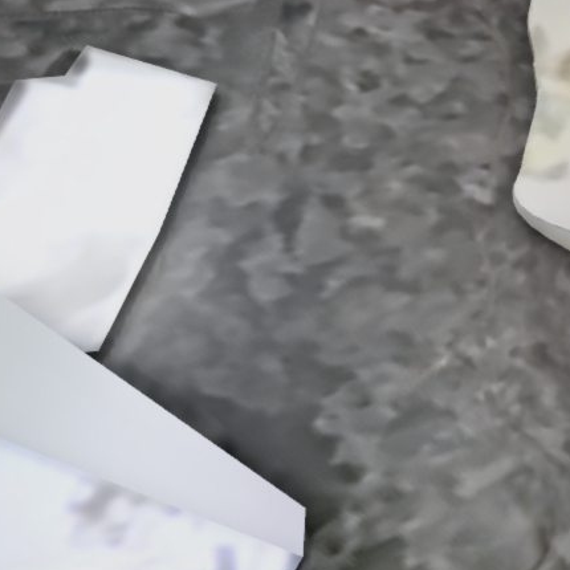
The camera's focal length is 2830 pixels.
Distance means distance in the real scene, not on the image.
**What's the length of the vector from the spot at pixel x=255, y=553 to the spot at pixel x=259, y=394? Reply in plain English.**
The estimated distance from the spot at pixel x=259, y=394 to the spot at pixel x=255, y=553 is 56 millimetres.

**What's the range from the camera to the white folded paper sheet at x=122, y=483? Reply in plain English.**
The camera is separated from the white folded paper sheet at x=122, y=483 by 904 millimetres.

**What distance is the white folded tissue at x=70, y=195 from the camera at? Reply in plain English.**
The camera is separated from the white folded tissue at x=70, y=195 by 945 millimetres.

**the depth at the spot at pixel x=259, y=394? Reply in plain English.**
Looking through the camera, the spot at pixel x=259, y=394 is about 924 millimetres away.

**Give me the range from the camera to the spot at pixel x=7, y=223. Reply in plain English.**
The camera's distance to the spot at pixel x=7, y=223 comes out to 938 millimetres.

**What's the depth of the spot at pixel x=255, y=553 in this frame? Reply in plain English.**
Along the camera's viewing axis, the spot at pixel x=255, y=553 is 898 millimetres out.

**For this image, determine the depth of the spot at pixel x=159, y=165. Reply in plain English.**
From the viewpoint of this photo, the spot at pixel x=159, y=165 is 954 millimetres away.

